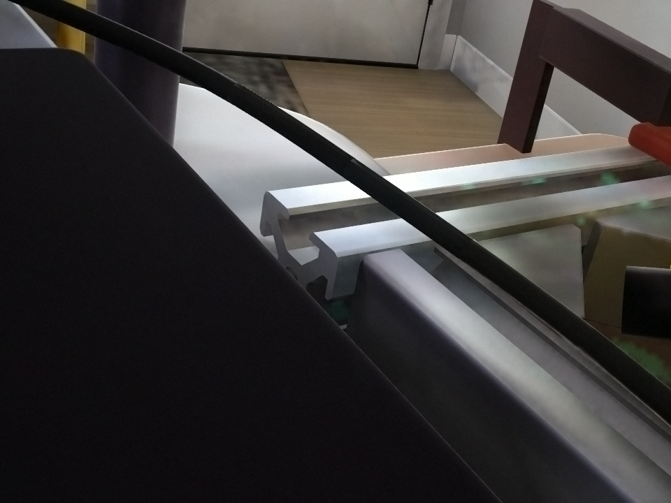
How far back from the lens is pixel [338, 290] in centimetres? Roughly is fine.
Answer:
23 cm
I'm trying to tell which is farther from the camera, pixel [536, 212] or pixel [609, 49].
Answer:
pixel [609, 49]
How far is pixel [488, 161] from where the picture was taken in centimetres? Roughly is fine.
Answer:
40 cm
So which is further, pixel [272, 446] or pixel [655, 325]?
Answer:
pixel [655, 325]
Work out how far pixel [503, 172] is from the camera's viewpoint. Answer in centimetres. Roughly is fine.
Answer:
29 cm
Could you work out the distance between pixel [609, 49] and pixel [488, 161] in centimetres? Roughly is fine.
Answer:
7 cm
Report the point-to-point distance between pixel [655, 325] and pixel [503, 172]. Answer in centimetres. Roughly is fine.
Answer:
10 cm
